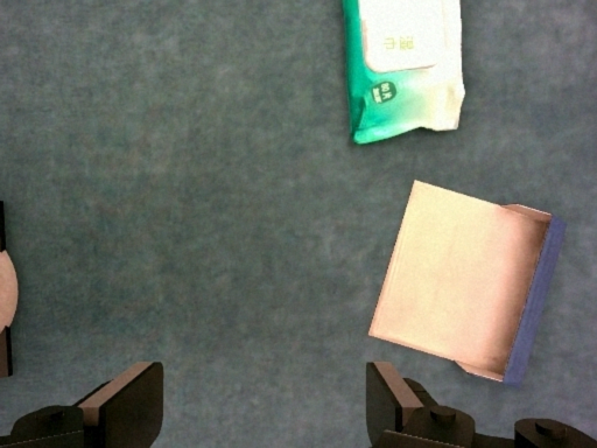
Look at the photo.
Query: Tell me the distance from the camera to the wet wipes pack @ (415,83). Report lengths in centimeters. Roughly is fine. Tell me briefly.
Result: Roughly 37cm.
Query: Tell me the distance from the camera to the spot at (532,294). Report lengths in centimeters. Roughly is fine. Tell me briefly.
Result: Roughly 36cm.
Query: Tell me the distance from the camera to the spot at (370,44). Report lengths in centimeters. Roughly is fine. Tell me briefly.
Result: Roughly 36cm.
Query: Tell me the distance from the camera to the open box @ (437,300). Report lengths in centimeters. Roughly is fine. Tell me briefly.
Result: Roughly 39cm.
Query: Tell me the distance from the camera to the spot at (416,96). Report lengths in centimeters. Roughly is fine. Tell me briefly.
Result: Roughly 37cm.
Query: Tell me the distance from the camera to the spot at (429,43). Report lengths in centimeters. Roughly is fine. Tell me briefly.
Result: Roughly 36cm.
Query: What depth does the camera see the spot at (524,261) at? Report lengths in centimeters. Roughly is fine. Tell me briefly.
Result: Approximately 39cm.
Query: What's the straight distance from the open box @ (437,300) over to the wet wipes pack @ (415,83)? Report lengths in centimeters. Roughly is fine. Tell me briefly.
Result: About 21cm.
